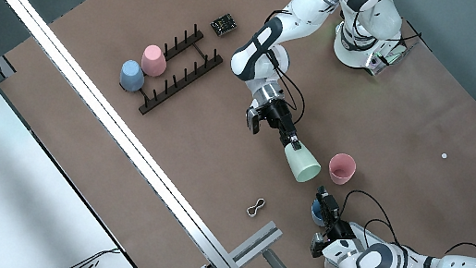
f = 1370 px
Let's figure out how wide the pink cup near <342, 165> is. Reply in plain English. I'd estimate 0.3 ft.
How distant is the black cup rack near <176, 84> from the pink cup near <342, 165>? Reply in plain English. Just about 1.9 ft.
